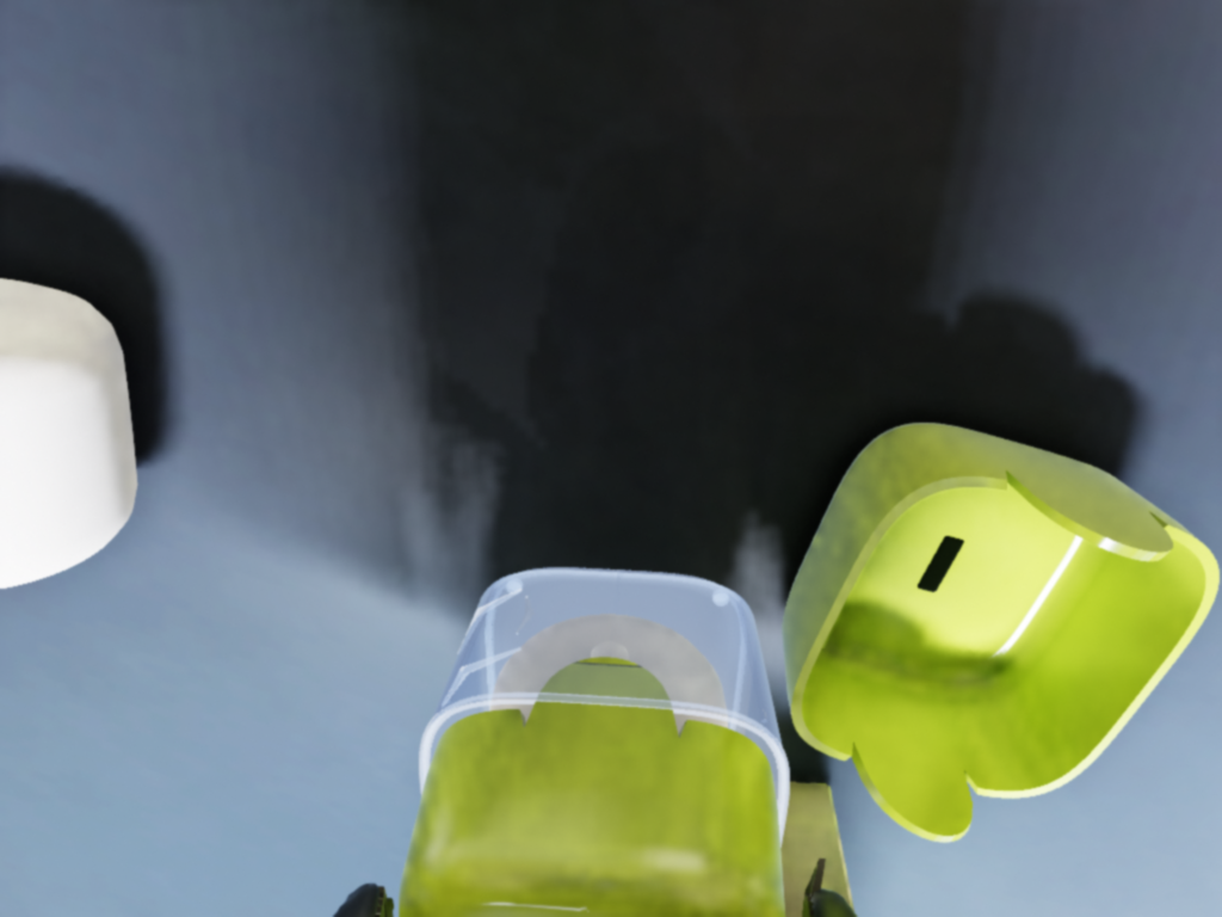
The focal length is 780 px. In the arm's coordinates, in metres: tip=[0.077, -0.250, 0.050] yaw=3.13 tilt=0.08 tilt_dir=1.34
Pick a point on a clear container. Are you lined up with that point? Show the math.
Clear container: at (687, 626)
Where the gripper would land: (600, 876)
Offset right in the picture ≈ 0.011 m
Offset up in the picture ≈ 0.025 m
Picture right, in the arm's axes = (cos(yaw), sin(yaw)) = (cos(3.13), sin(3.13)) = (-1.000, 0.012)
Picture up, in the arm's axes = (-sin(yaw), cos(yaw)) = (-0.012, -1.000)
Move = offset right · picture right + offset up · picture up = 0.011 · (-1.000, 0.012) + 0.025 · (-0.012, -1.000) = (-0.011, -0.025) m
Goal = tip + move = (0.077, -0.250) + (-0.011, -0.025) = (0.066, -0.275) m
Length of the move = √((-0.011)² + (-0.025)²) = 0.027 m
Lined up (within 0.02 m)? 0.027 ≥ 0.02, so no
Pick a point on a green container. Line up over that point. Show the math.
Green container: at (1024, 639)
Where the gripper would land: (600, 876)
Offset right in the picture ≈ 0.063 m
Offset up in the picture ≈ 0.015 m
Picture right, in the arm's axes = (cos(yaw), sin(yaw)) = (cos(3.13), sin(3.13)) = (-1.000, 0.012)
Picture up, in the arm's axes = (-sin(yaw), cos(yaw)) = (-0.012, -1.000)
Move = offset right · picture right + offset up · picture up = 0.063 · (-1.000, 0.012) + 0.015 · (-0.012, -1.000) = (-0.063, -0.014) m
Goal = tip + move = (0.077, -0.250) + (-0.063, -0.014) = (0.014, -0.264) m
Length of the move = √((-0.063)² + (-0.014)²) = 0.065 m
Lined up before the move (within 0.02 m)? 0.065 ≥ 0.02, so no
